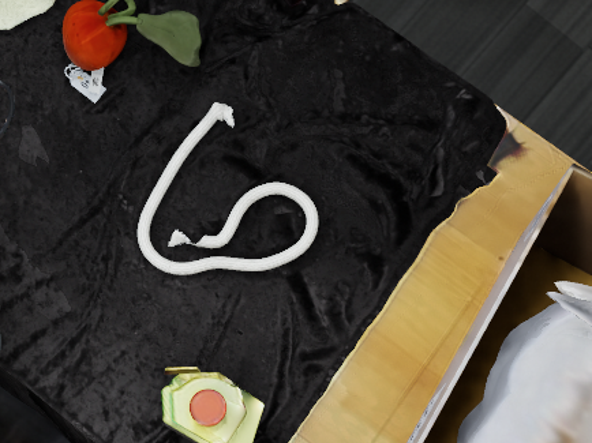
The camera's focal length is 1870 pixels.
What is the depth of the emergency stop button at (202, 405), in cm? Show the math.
Actual size ≈ 11.3 cm
Endpoints: (167, 384), (254, 436)
Size in pixels = √((254 − 167)² + (436 − 384)²) = 101 px
Depth = focal length × actual size ÷ size in pixels = 1870 × 11.3 ÷ 101 = 209.2 cm
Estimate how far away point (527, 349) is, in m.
1.847
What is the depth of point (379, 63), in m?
2.215
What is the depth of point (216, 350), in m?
2.152
